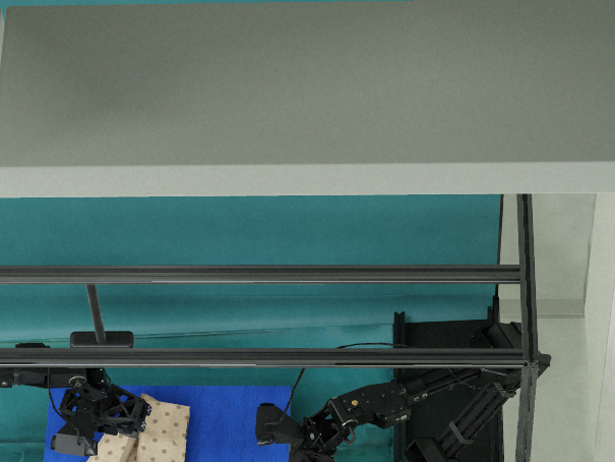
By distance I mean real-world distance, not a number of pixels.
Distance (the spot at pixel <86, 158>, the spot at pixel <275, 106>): 0.2 meters.
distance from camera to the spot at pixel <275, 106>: 2.5 meters.
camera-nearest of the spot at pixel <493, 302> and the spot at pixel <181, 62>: The spot at pixel <181, 62>.
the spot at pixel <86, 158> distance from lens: 2.5 meters.
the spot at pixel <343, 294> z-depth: 4.7 meters.
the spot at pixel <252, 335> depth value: 4.8 meters.
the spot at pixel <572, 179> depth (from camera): 2.5 meters.
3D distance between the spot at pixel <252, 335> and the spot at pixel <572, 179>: 2.4 meters.
